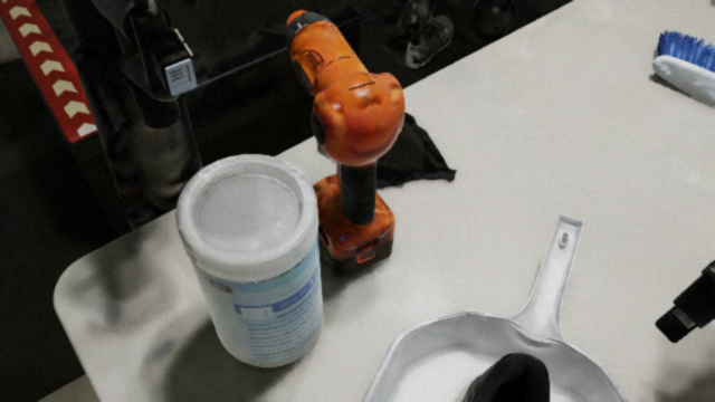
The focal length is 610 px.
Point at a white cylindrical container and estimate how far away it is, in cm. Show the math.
Location: (277, 333)
Opposite edges: (212, 319), (321, 295)
Size in pixels = sqrt((321 - 212)^2 + (319 - 295)^2) = 112 px
Real size: about 10.1 cm
Depth = focal length * real size / size in pixels = 610 * 10.1 / 112 = 55.0 cm
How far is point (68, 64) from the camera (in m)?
1.409
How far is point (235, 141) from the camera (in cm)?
156.7
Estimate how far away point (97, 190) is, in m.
1.414
